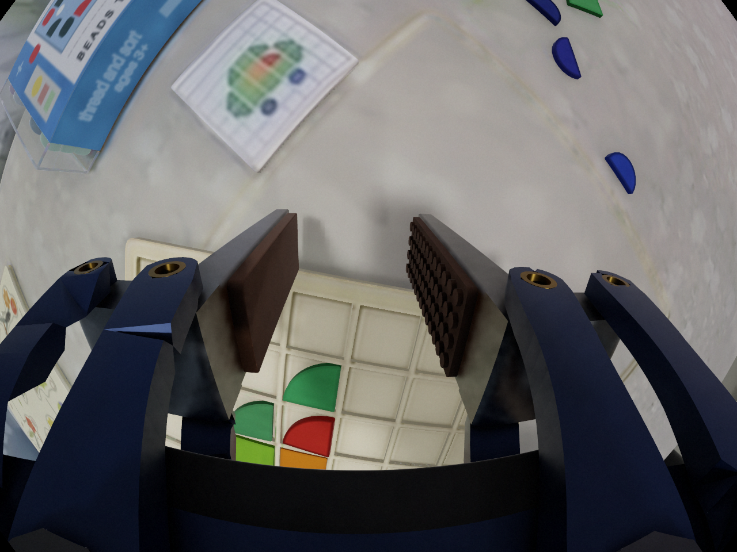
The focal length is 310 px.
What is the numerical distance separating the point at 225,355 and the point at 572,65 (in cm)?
18.5

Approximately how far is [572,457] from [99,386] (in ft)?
0.115

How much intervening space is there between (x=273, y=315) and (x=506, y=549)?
0.214 ft

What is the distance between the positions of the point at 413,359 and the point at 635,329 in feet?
0.354

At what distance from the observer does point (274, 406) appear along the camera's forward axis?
14.3 cm

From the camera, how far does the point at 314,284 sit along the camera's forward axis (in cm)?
12.8

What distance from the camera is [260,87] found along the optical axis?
117mm

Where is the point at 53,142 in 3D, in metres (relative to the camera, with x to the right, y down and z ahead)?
(-0.162, -0.069, 0.088)

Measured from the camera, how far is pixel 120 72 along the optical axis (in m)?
0.100

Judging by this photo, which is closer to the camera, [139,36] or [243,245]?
[243,245]

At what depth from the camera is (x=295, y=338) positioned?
135 mm

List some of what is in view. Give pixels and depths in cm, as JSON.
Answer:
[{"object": "small pattern card", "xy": [261, 91], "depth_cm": 11.7}]

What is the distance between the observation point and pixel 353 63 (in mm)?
114

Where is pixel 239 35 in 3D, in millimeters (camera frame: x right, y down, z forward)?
(-64, -120, 111)

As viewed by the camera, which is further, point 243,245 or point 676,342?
point 243,245

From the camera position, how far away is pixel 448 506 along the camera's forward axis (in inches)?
0.65

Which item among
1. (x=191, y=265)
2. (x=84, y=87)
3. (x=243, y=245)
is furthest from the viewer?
(x=84, y=87)

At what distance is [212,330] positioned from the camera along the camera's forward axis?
0.138 ft
